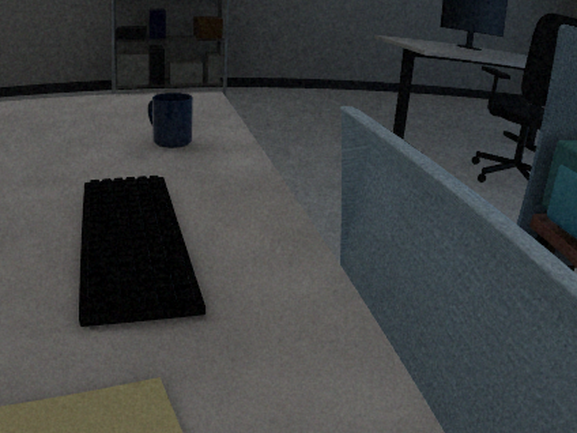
<question>Depth reading at the keyboard seen at (143, 258)?</question>
<answer>56.6 cm.</answer>
<question>Pick the nearer of the desk mug seen at (174, 130) and the spot at (59, 357).</question>
<answer>The spot at (59, 357).</answer>
<question>When you look at this picture and think about how far things are from the camera, which would you say is nearer, the spot at (245, 317) or the spot at (149, 403)?</question>
<answer>The spot at (149, 403).</answer>
<question>distance from the desk mug seen at (174, 130) to the keyboard seen at (143, 258)?</question>
<answer>45.0 cm.</answer>
